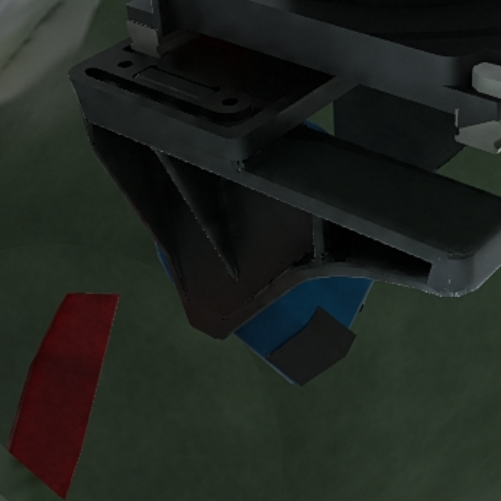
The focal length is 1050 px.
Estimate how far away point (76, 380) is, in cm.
39.8
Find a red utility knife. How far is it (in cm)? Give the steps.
Location: (52, 451)
Edge pixels: (26, 377), (93, 397)
Apparent size = sqrt((93 - 26)^2 + (397 - 377)^2) = 70 px
Real size ≈ 2.6 cm
Distance = focal length * real size / apparent size = 1050 * 2.6 / 70 = 39.0 cm
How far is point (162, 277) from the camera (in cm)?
45.1
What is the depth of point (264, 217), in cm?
23.6
